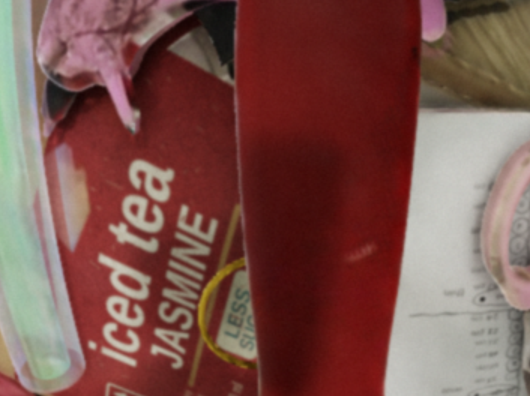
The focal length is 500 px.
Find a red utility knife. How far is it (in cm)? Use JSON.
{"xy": [332, 249], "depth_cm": 7.9}
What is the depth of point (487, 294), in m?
0.197
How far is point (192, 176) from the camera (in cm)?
18.0
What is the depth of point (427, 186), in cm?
17.5
